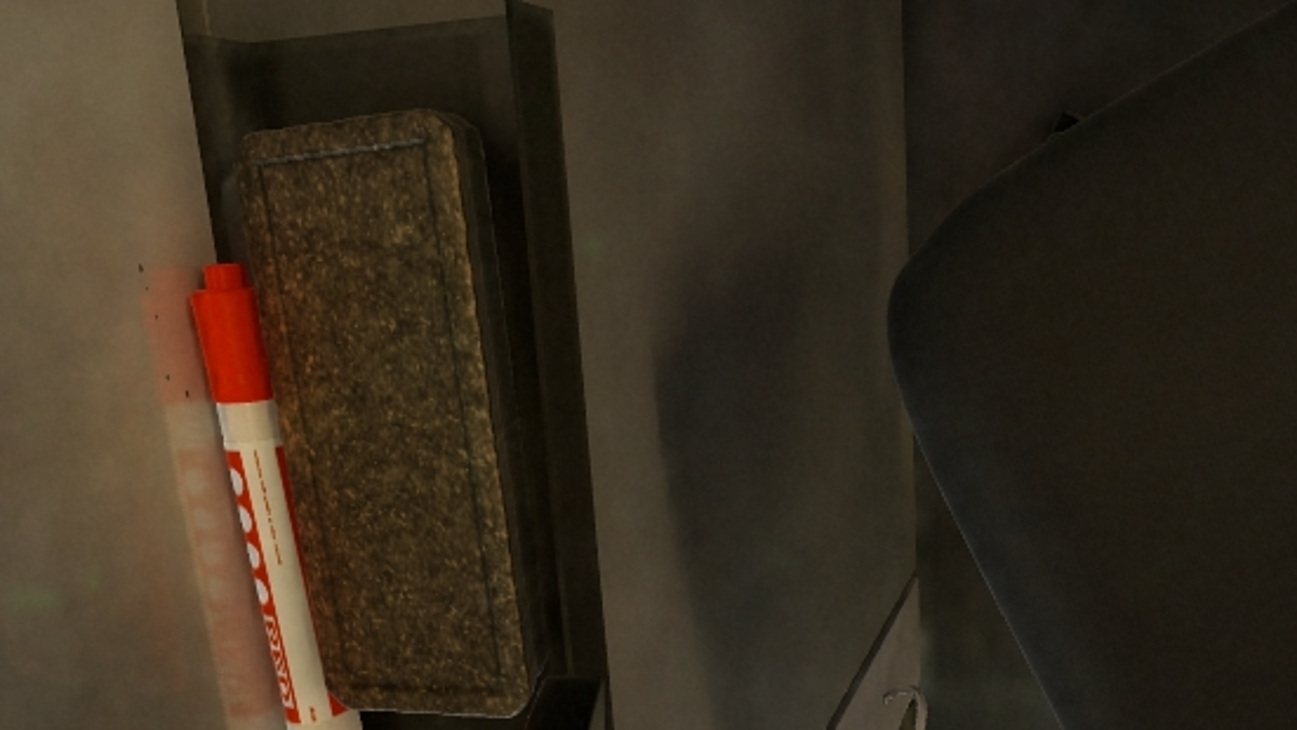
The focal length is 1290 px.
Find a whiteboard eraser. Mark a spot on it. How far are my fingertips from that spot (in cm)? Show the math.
Where the fingertips would meet: pixel (940, 709), depth ≈ 16.8 cm
Whiteboard eraser: pixel (417, 321), depth ≈ 26.1 cm
Ahead = object depth − fingertip depth = 26.1 − 16.8 = 9.3 cm
Right of the fingertips ≈ -8.7 cm
Down from the fingertips ≈ -6.5 cm
Total distance = √(ahead² + right² + down²) = √(9.3² + (-8.7)² + (-6.5)²) = 14.3 cm
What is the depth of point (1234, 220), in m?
0.364
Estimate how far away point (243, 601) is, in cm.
29.7
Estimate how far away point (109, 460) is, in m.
0.258
